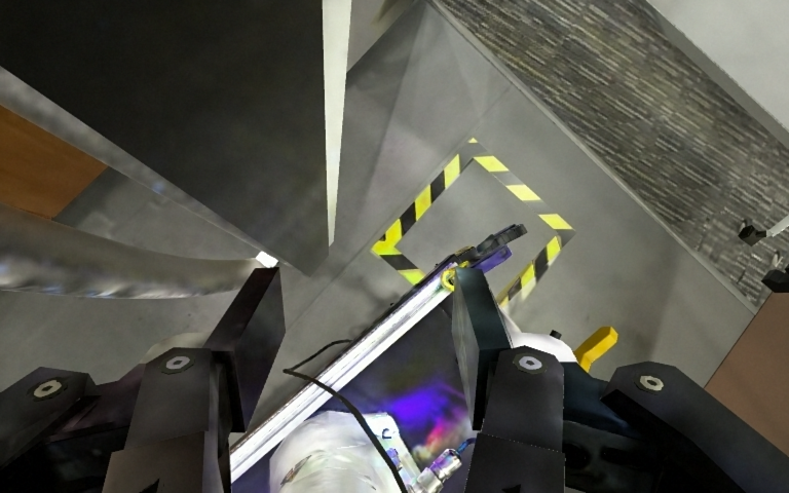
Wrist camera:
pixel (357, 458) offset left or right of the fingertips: left 3 centimeters
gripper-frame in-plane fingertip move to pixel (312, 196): left 7 centimeters / down 7 centimeters
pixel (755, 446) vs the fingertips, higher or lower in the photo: lower
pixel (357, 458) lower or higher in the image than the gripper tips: lower
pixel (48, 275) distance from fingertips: 11 centimeters
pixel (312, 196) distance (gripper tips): 32 centimeters
